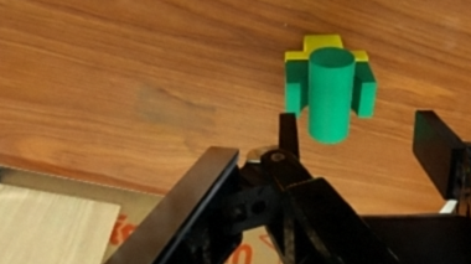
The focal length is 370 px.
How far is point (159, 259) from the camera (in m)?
0.077
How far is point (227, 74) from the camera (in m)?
0.325
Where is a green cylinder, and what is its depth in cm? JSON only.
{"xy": [326, 67], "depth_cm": 22.6}
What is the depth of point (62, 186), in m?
0.419
